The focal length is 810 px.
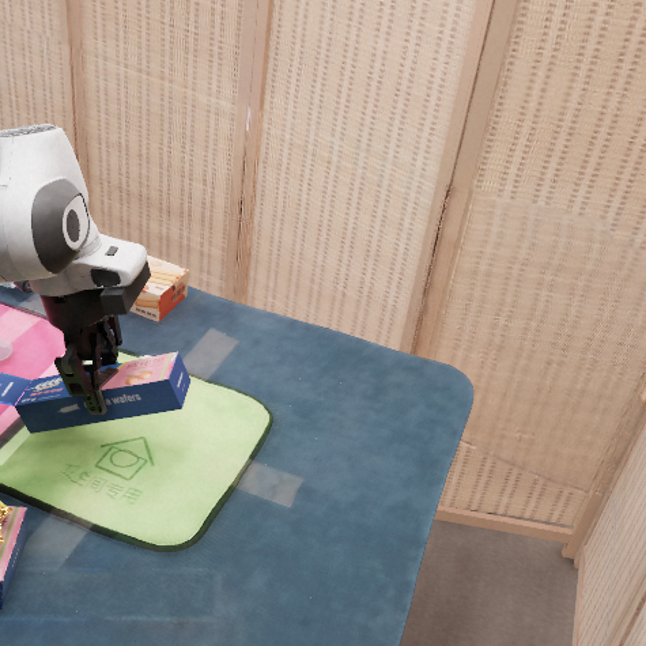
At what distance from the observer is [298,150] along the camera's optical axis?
163.6cm

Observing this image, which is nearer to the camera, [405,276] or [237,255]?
[405,276]

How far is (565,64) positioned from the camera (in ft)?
4.293

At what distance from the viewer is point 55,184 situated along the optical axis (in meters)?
0.791

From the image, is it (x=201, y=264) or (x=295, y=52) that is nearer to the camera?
(x=295, y=52)

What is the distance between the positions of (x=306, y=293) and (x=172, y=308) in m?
0.539

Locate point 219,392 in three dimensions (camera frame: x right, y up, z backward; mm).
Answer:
(-146, -98, -1145)

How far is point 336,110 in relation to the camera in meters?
1.537

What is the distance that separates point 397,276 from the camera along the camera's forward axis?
1603mm

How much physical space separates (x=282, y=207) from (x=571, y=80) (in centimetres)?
65.6

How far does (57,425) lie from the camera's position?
1007mm

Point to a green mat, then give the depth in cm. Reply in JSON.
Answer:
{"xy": [136, 465], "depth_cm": 101.6}

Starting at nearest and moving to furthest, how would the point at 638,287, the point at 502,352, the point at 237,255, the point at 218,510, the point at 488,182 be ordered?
the point at 218,510 → the point at 488,182 → the point at 638,287 → the point at 502,352 → the point at 237,255

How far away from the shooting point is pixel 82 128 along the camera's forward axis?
6.316 ft

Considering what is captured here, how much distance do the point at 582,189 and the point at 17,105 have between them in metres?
1.390

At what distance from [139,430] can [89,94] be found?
3.581 ft

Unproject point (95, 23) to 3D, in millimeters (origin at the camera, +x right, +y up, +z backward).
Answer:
(-497, 655, -1763)

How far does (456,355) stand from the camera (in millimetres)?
1655
